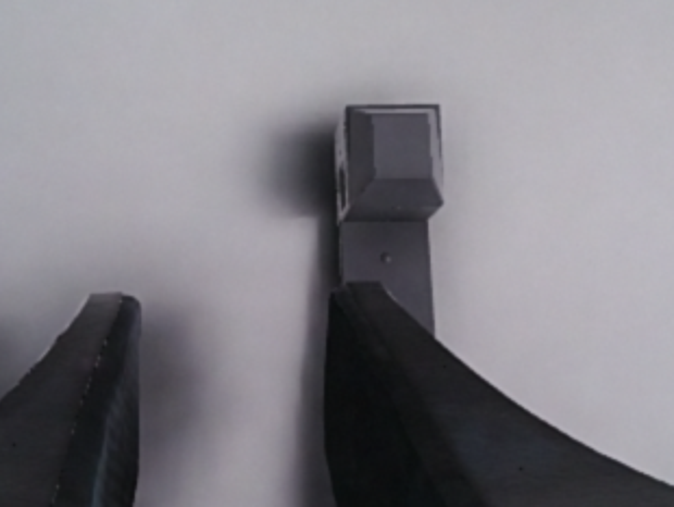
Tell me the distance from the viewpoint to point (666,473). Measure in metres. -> about 0.165 metres
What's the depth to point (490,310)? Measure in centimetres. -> about 16.2 centimetres
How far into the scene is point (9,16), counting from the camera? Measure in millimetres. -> about 153 millimetres
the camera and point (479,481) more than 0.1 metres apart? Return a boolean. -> false
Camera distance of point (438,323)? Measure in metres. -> about 0.161 metres
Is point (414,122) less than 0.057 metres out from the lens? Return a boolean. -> false
